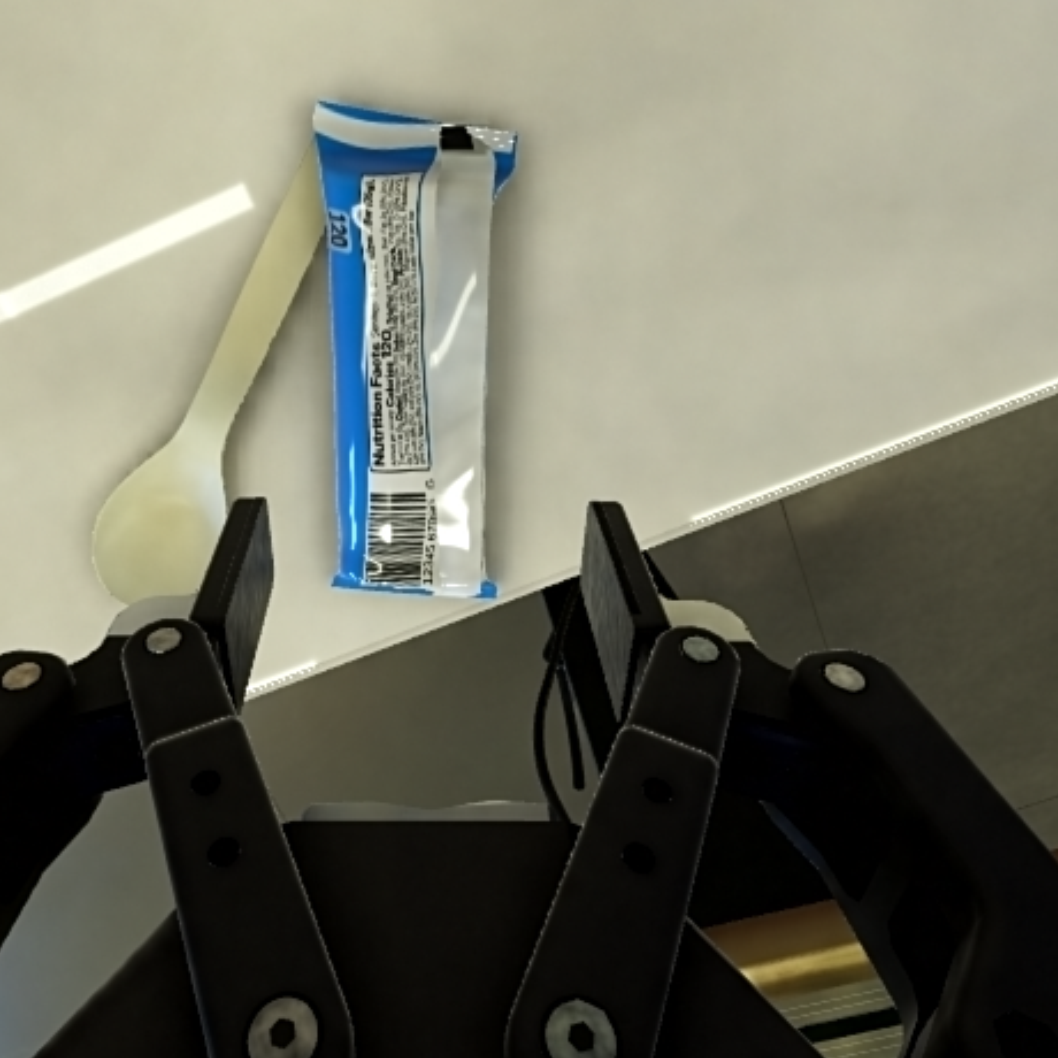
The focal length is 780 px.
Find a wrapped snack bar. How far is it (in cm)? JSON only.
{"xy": [419, 330], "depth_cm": 19.7}
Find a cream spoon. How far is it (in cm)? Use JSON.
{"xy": [152, 516], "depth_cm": 23.0}
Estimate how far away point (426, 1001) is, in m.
0.07
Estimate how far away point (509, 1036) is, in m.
0.07
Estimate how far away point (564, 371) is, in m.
0.22
